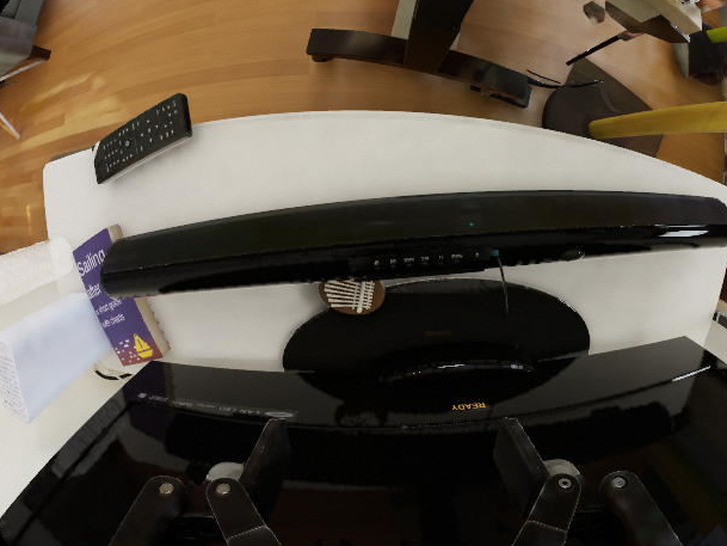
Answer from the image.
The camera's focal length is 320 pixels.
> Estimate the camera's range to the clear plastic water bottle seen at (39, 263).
29.0 centimeters.
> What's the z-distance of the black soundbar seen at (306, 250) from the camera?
26.0 centimeters.
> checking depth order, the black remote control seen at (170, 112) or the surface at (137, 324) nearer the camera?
The black remote control seen at (170, 112).
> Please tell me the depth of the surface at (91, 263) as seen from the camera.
33.6 centimeters.
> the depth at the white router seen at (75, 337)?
31.8 centimeters.
